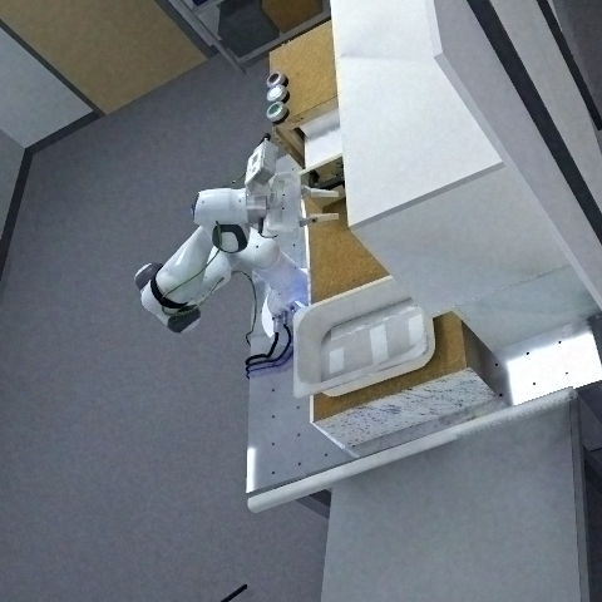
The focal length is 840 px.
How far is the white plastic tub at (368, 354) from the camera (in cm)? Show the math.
Actual span ≈ 28.2 cm
Opposite edges: (341, 293), (372, 384)
Apparent span = √((372 - 341)² + (384 - 293)²) = 96 px
Depth = focal length · actual span / apparent span = 840 · 28.2 / 96 = 246.8 cm
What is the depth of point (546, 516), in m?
2.081
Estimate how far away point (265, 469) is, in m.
2.590
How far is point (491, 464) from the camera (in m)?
2.227
